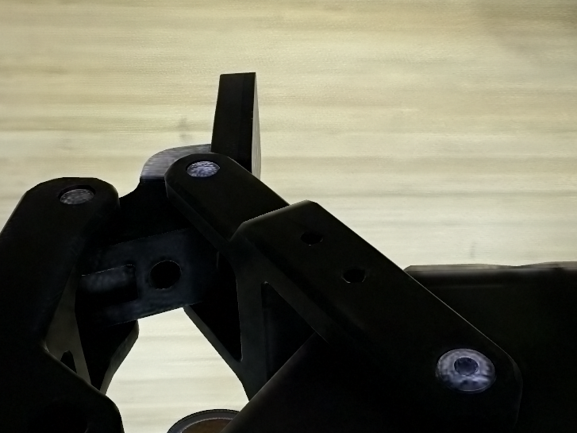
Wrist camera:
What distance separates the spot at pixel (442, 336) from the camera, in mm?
81 mm
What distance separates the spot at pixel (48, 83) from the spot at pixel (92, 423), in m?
0.431 m
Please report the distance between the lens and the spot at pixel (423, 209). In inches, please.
21.9 in
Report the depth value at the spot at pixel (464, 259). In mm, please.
589 mm
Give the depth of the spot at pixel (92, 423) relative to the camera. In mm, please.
79 mm
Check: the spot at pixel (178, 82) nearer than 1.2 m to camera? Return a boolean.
True
